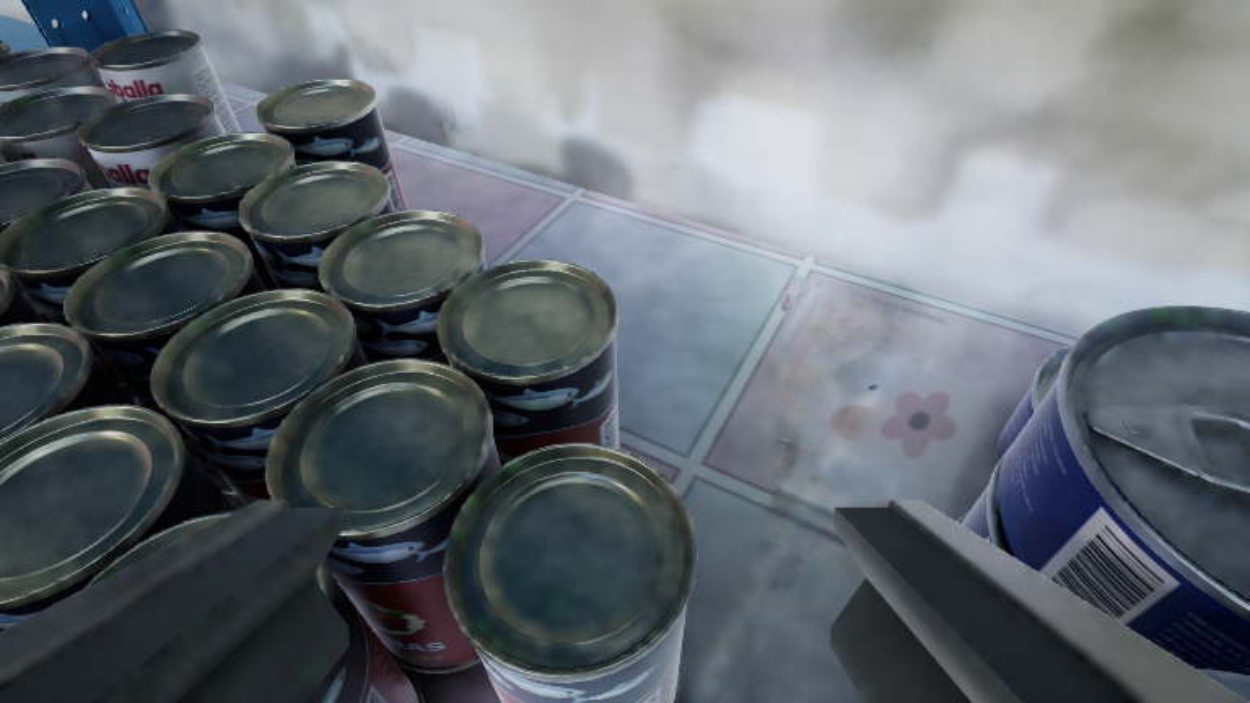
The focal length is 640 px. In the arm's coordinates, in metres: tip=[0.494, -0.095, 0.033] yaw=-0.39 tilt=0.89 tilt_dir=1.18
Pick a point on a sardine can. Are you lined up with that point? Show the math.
Sardine can: at (581, 541)
Going straight down, the gripper lands at: (600, 663)
Gap right in the picture ≈ -0.004 m
Gap up in the picture ≈ 0.026 m
Picture right, in the arm's axes = (cos(yaw), sin(yaw)) = (cos(-0.39), sin(-0.39)) = (0.925, -0.380)
Picture up, in the arm's axes = (-sin(yaw), cos(yaw)) = (0.380, 0.925)
Move = gap right × picture right + gap up × picture up = -0.004 × (0.925, -0.380) + 0.026 × (0.380, 0.925) = (0.006, 0.026) m
New position = tip + move = (0.494, -0.095) + (0.006, 0.026) = (0.500, -0.069) m
Length of the move = √(0.006² + 0.026²) = 0.027 m
Lined up (within 0.02 m)? 0.027 ≥ 0.02, so no
